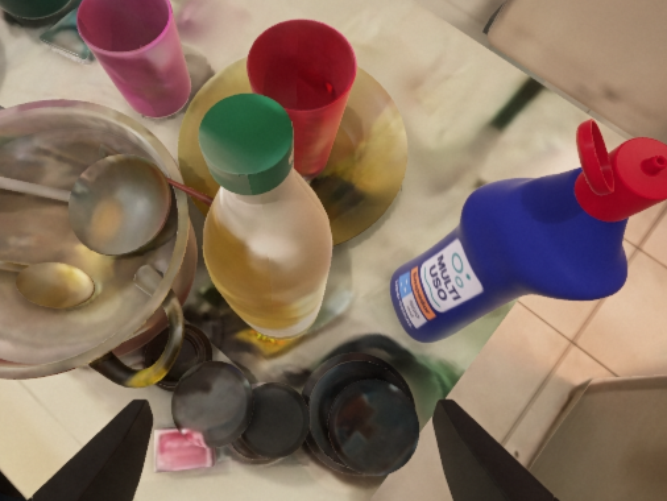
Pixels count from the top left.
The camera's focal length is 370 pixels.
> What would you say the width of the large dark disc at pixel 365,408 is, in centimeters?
7.8 centimeters
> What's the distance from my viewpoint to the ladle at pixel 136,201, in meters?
0.300 meters
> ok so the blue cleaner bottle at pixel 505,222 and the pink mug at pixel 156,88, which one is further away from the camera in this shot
the pink mug
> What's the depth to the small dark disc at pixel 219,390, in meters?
0.326 meters
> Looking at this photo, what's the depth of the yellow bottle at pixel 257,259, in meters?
0.169 meters
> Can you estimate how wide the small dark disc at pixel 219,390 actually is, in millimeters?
74 millimeters
